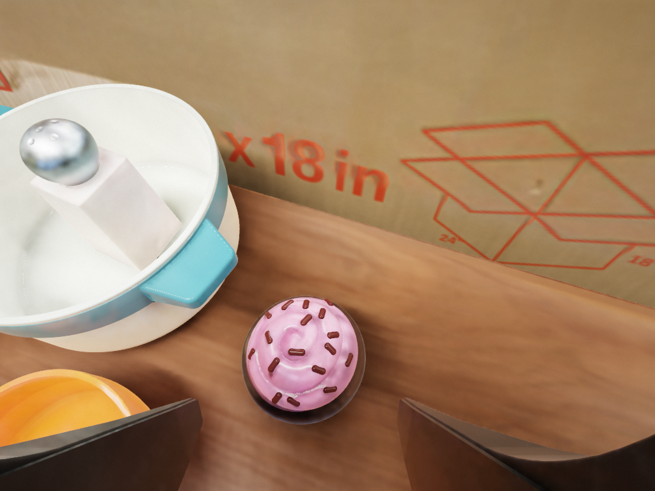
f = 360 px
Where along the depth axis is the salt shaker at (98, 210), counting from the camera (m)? 0.154 meters.
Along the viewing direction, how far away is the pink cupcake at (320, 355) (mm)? 127 millimeters.
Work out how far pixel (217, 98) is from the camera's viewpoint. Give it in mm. 220 millimeters.
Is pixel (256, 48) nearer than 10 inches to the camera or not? Yep.
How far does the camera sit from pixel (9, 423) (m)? 0.151 meters.
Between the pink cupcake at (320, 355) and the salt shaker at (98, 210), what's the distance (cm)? 11.1 centimeters.
